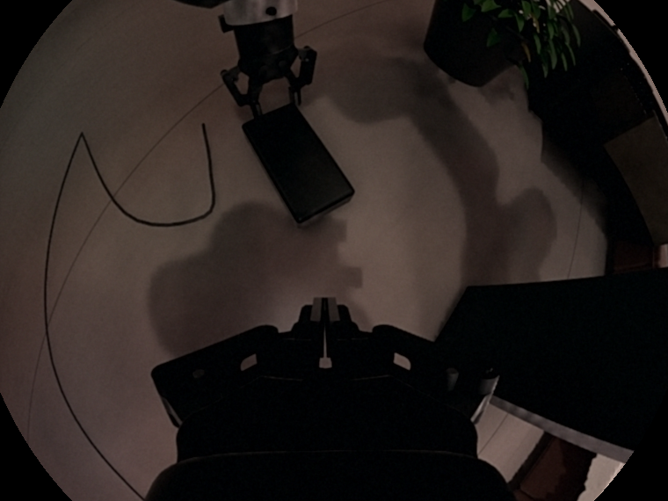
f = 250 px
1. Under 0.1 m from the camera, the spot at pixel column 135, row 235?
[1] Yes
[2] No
2
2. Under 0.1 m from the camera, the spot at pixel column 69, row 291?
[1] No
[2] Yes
1
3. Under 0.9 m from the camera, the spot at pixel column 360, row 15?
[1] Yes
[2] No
1
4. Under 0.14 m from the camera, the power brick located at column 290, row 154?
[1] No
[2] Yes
1
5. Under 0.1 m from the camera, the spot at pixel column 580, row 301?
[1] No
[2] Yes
1
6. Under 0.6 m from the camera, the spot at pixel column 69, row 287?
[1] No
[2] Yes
2
